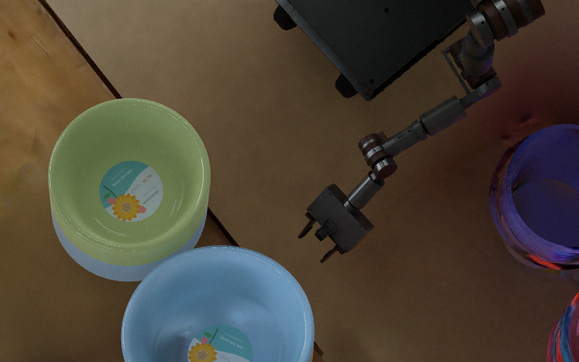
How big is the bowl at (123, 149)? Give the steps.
Actual size: about 34.6 cm
Edge pixels: (48, 176), (210, 176)
Size in pixels = 210 - 48 = 162 px
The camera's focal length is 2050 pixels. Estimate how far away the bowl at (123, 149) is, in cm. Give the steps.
Distance from the camera = focal length * actual size / size in pixels = 2050 * 34.6 / 162 = 437.8 cm
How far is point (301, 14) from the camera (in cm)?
525.0
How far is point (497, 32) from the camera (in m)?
4.443
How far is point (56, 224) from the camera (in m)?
4.477
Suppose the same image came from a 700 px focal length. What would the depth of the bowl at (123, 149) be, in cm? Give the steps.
Distance from the camera = focal length * actual size / size in pixels = 700 * 34.6 / 162 = 149.5 cm
